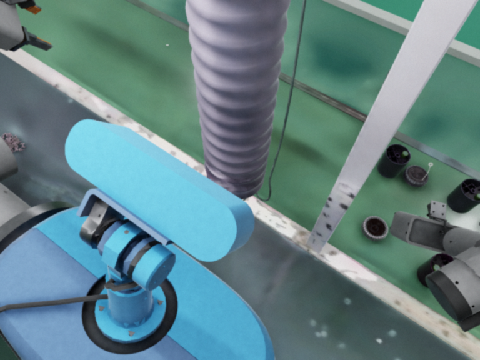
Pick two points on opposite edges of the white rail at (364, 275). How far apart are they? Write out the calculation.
Real size: about 4.5 cm
Edges: (358, 285), (369, 269)
Size in the image = sqrt((369 - 358)^2 + (285 - 269)^2) = 19 px
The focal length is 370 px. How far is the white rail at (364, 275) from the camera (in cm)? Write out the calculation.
Distance from the camera = focal length * real size / size in the image = 370 * 4.5 / 19 = 87.6 cm
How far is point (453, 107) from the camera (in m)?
1.09
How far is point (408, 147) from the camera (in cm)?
102.1
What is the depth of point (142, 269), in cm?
26.7
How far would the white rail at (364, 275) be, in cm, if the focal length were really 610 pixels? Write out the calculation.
Distance from the camera = focal length * real size / size in the image = 610 * 4.5 / 19 = 144.5 cm
